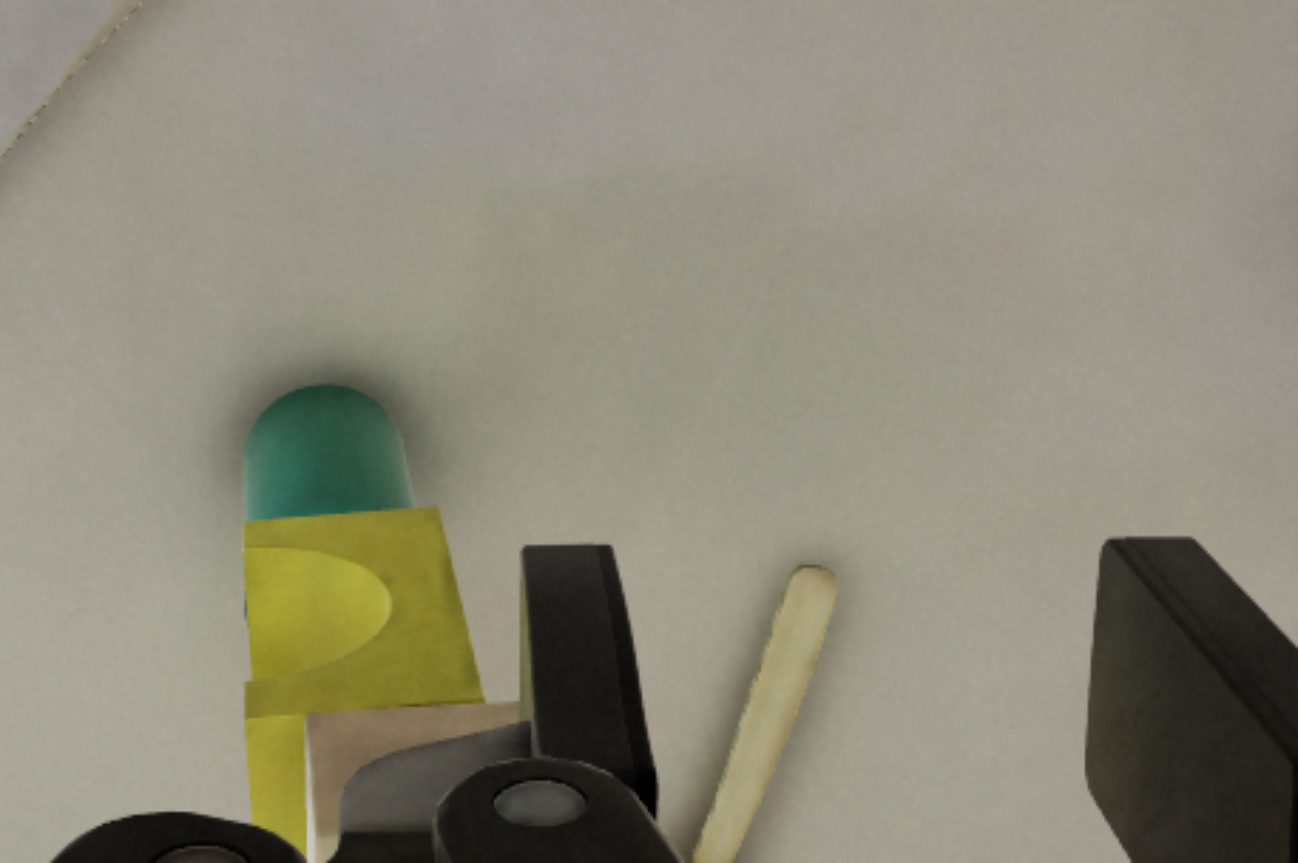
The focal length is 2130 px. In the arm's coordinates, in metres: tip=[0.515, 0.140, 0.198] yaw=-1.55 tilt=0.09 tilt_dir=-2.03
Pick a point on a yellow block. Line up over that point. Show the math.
Yellow block: at (356, 591)
Where the gripper would land: (512, 100)
Gap right in the image ≈ -0.031 m
Gap up in the image ≈ -0.053 m
Image right, in the arm's axes = (cos(yaw), sin(yaw)) = (cos(-1.55), sin(-1.55)) = (0.021, -1.000)
Image up, in the arm's axes = (-sin(yaw), cos(yaw)) = (1.000, 0.021)
Move = gap right · image right + gap up · image up = -0.031 · (0.021, -1.000) + (-0.053) · (1.000, 0.021) = (-0.054, 0.030) m
Goal = tip + move = (0.515, 0.140) + (-0.054, 0.030) = (0.461, 0.170) m
Length of the move = √((-0.054)² + 0.030²) = 0.062 m
Lined up already (within 0.02 m)? 0.062 ≥ 0.02, so no
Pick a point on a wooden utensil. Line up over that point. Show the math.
Wooden utensil: at (754, 730)
Where the gripper would land: (512, 100)
Gap right in the image ≈ 0.046 m
Gap up in the image ≈ -0.121 m
Image right, in the arm's axes = (cos(yaw), sin(yaw)) = (cos(-1.55), sin(-1.55)) = (0.021, -1.000)
Image up, in the arm's axes = (-sin(yaw), cos(yaw)) = (1.000, 0.021)
Move = gap right · image right + gap up · image up = 0.046 · (0.021, -1.000) + (-0.121) · (1.000, 0.021) = (-0.120, -0.049) m
Goal = tip + move = (0.515, 0.140) + (-0.120, -0.049) = (0.395, 0.091) m
Length of the move = √((-0.120)² + (-0.049)²) = 0.130 m
Lined up already (within 0.02 m)? 0.130 ≥ 0.02, so no
